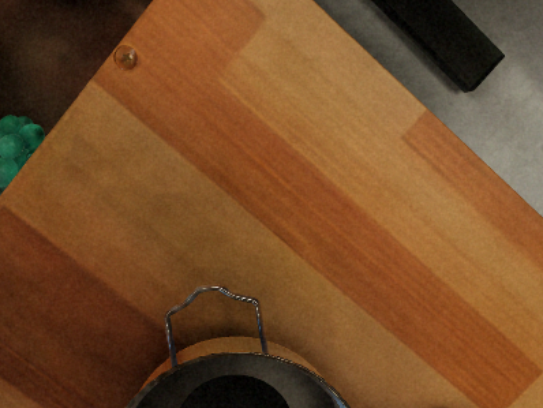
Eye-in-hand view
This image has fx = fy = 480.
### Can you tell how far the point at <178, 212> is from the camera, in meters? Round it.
0.19 meters

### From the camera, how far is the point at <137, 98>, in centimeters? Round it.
18 centimeters

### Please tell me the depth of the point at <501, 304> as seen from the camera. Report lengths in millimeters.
210 millimeters

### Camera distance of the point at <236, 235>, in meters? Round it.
0.19 meters

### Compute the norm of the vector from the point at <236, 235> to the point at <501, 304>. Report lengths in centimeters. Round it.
12 centimeters

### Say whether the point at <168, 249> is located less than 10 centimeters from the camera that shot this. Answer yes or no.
no

